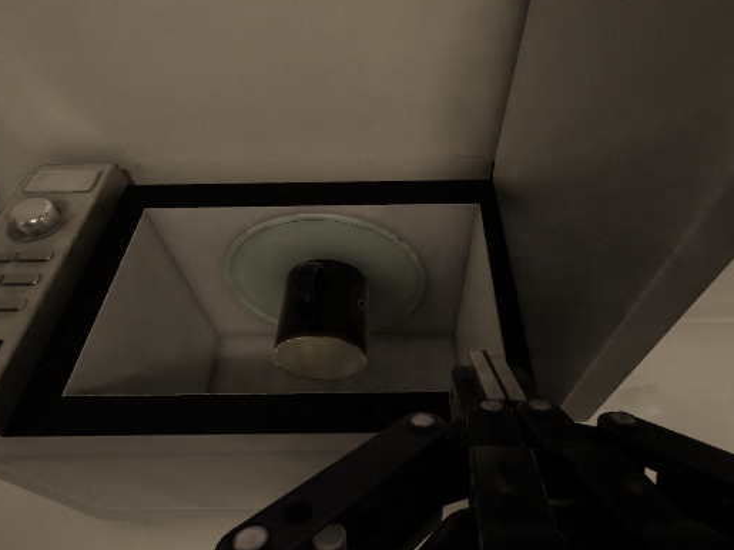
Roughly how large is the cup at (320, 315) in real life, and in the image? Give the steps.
Real size ≈ 12.4 cm
Endpoints: (319, 380), (321, 259)
Size in the image = √((321 - 319)² + (380 - 259)²) = 121 px
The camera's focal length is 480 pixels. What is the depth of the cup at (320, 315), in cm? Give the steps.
Depth = focal length · real size / size in the image = 480 · 12.4 / 121 = 49.2 cm
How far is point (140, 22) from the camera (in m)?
0.35
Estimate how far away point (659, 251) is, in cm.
17.0
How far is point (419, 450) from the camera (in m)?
0.10
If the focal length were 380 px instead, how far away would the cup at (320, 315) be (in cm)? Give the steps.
Depth = focal length · real size / size in the image = 380 · 12.4 / 121 = 38.9 cm
